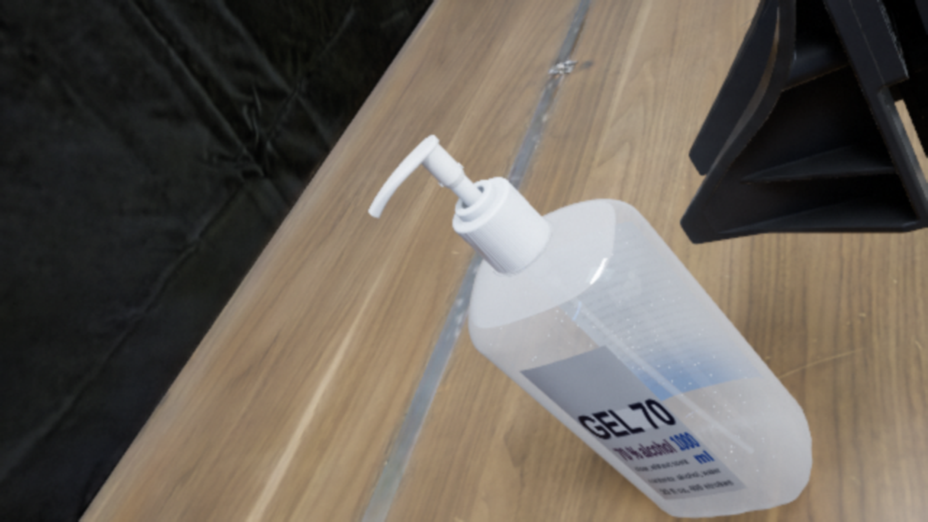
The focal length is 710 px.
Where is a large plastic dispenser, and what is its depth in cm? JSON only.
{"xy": [619, 376], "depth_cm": 30.8}
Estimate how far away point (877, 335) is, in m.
0.44
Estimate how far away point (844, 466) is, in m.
0.39
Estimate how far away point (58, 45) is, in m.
0.57
